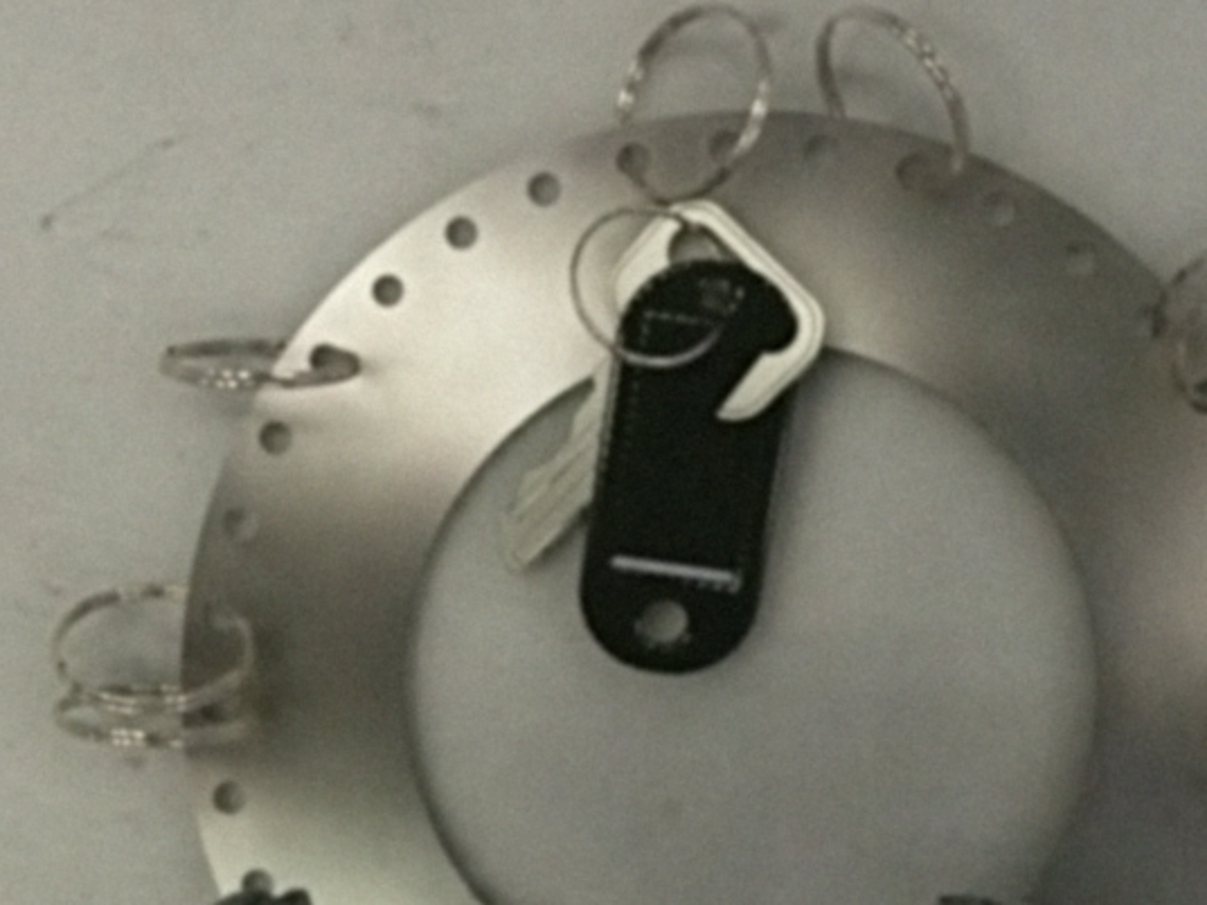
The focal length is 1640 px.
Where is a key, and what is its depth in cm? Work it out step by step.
Position in the image: (721, 419)
Endpoints: (605, 652), (717, 205)
Size in pixels = √((717 − 605)² + (652 − 205)²) = 461 px
Physical size ≈ 5.5 cm
Distance from the camera = focal length × physical size / size in pixels = 1640 × 5.5 / 461 = 19.6 cm
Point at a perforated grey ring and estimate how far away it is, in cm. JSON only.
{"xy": [1147, 856], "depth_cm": 19.9}
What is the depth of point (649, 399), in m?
0.193
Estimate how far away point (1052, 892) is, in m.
0.200
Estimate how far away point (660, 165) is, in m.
0.199
